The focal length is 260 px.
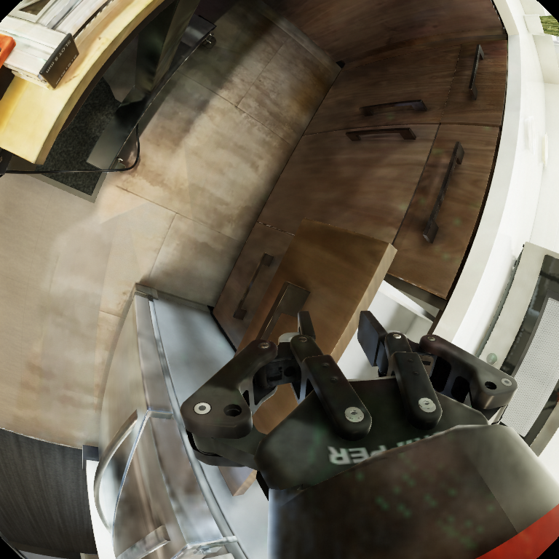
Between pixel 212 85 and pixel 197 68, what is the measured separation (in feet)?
0.30

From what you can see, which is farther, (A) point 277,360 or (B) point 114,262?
(B) point 114,262

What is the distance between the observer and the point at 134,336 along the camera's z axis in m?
0.60

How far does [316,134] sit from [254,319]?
761mm

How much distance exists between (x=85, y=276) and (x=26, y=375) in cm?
59.1

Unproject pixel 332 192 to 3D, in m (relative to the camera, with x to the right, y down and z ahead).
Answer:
(0.145, -0.235, 0.672)

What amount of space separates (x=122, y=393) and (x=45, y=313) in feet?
1.78

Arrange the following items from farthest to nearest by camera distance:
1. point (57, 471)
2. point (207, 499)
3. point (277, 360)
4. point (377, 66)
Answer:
point (57, 471) → point (377, 66) → point (207, 499) → point (277, 360)

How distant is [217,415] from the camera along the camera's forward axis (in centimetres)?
7.3

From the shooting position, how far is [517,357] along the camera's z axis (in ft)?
1.31

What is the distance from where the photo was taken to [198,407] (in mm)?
76

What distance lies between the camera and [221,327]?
2.944 ft

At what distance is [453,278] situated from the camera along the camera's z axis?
1.214 feet

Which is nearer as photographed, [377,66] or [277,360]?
[277,360]

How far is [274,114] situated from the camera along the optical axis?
89.9 cm

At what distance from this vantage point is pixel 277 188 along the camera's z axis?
0.91m

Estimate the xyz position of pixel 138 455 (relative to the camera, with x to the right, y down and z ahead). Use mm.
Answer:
(-255, 318, 351)
